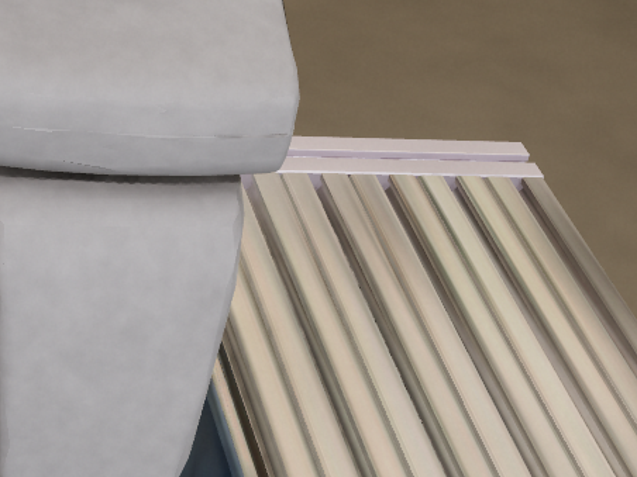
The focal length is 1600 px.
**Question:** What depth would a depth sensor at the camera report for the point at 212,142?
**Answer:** The distance from the camera to the point at 212,142 comes out to 29.3 centimetres.

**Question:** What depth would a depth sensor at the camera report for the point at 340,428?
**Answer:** The distance from the camera to the point at 340,428 comes out to 74.8 centimetres.

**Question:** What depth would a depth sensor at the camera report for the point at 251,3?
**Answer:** The distance from the camera to the point at 251,3 comes out to 30.7 centimetres.

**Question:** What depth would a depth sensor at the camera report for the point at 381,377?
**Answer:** The distance from the camera to the point at 381,377 comes out to 76.5 centimetres.

